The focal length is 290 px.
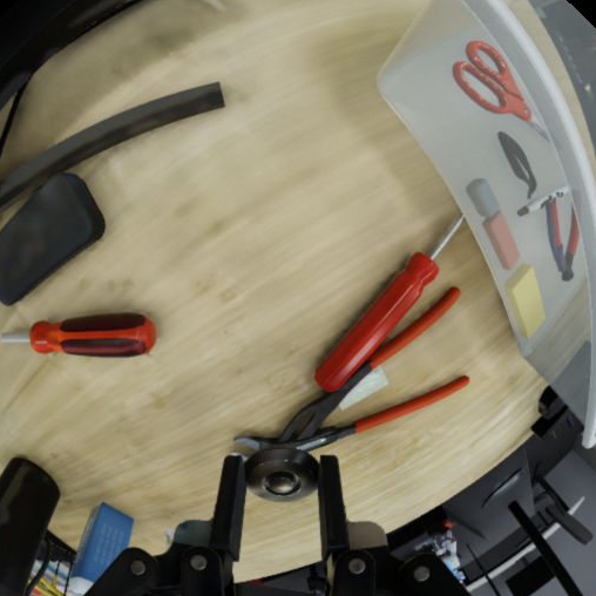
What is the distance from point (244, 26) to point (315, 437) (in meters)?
0.333

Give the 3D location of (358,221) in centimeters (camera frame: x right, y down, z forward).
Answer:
(4.2, -5.4, 19.5)

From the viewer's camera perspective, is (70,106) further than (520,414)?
No

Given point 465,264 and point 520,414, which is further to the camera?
point 520,414

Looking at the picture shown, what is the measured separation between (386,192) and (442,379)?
0.606ft

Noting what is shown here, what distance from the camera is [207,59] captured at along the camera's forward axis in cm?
14.4

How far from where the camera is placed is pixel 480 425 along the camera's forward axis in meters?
0.294

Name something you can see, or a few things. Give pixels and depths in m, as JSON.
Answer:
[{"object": "black whiteboard eraser", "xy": [53, 234], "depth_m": 0.139}, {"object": "pliers", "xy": [330, 433], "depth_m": 0.238}, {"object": "black water bottle", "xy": [21, 494], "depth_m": 0.162}, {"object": "red handled screwdriver", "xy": [114, 337], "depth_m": 0.160}, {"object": "round metal disc", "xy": [283, 472], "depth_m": 0.098}]

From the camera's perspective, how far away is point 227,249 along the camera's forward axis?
187 mm

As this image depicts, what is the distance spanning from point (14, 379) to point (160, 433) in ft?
0.560

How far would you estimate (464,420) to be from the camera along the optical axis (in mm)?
283

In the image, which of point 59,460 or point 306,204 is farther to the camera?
point 59,460

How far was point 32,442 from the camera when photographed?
0.673 feet

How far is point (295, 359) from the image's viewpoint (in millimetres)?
220

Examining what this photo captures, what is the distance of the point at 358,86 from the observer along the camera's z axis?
0.542 ft

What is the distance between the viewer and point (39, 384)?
18.9 cm

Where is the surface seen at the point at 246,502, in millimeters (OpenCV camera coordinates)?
(-58, 233, 269)

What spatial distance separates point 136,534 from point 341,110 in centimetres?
55.1
